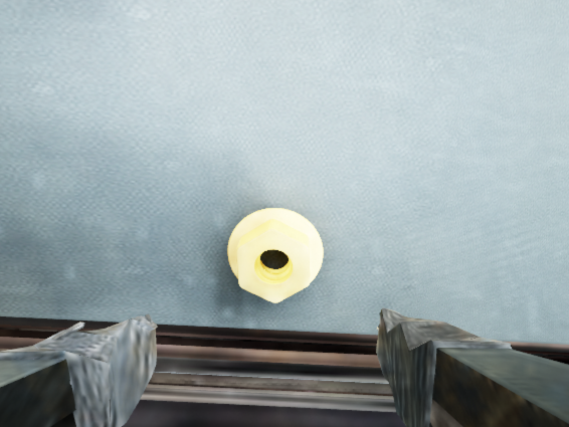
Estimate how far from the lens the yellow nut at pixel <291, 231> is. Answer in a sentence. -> Seen from the camera, the yellow nut at pixel <291, 231> lies at a depth of 12.3cm.
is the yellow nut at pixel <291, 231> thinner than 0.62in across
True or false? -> false
